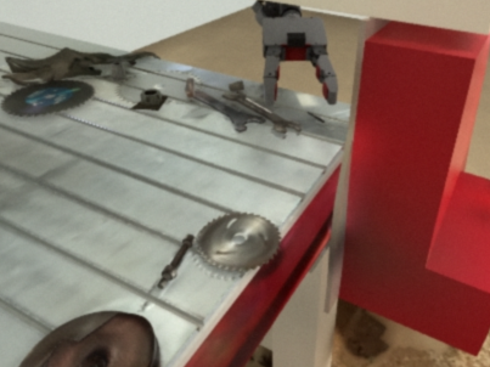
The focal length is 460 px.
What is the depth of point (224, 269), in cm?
59.4
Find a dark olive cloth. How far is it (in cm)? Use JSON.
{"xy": [60, 66], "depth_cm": 111.2}
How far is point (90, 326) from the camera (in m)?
0.505
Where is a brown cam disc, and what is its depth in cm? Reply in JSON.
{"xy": [128, 338], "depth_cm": 47.9}
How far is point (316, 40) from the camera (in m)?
1.029
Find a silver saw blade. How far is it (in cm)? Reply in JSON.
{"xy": [221, 248], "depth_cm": 62.6}
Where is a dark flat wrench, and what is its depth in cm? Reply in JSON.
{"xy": [202, 96], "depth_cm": 103.7}
